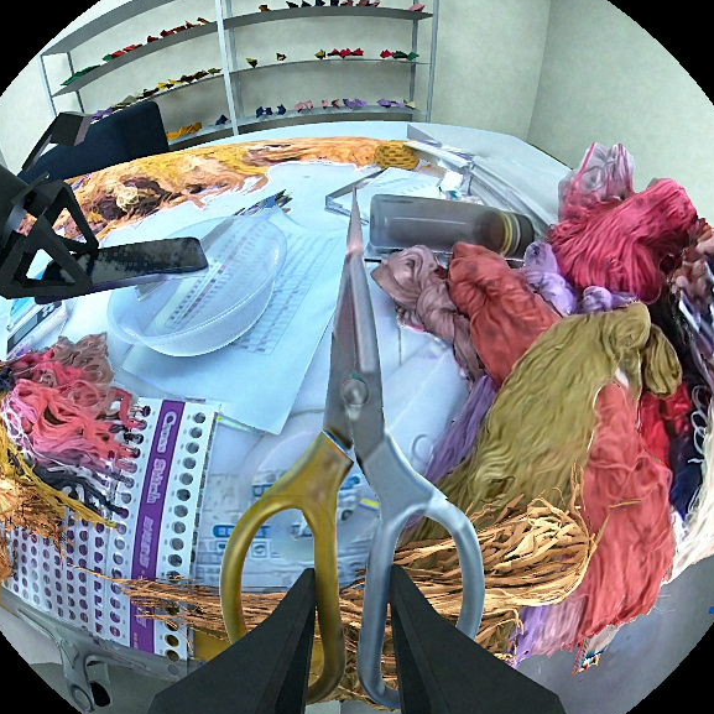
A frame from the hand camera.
**Question:** Figure out whether the dusty pink twisted skein at column 411, row 282 or the point at column 329, row 519 is nearer the camera.
**Answer:** The point at column 329, row 519

**Question:** Figure out whether the scissors at column 357, row 417 or the clear plastic bowl at column 248, row 267 is nearer the camera.
**Answer:** The scissors

**Question:** Figure out whether the point at column 509, row 411 or the point at column 452, row 167 is nearer the camera.
**Answer:** The point at column 509, row 411

**Question:** Figure out whether the navy skein at column 682, row 468 or the point at column 600, row 253 is nearer the camera.
**Answer:** The navy skein at column 682, row 468

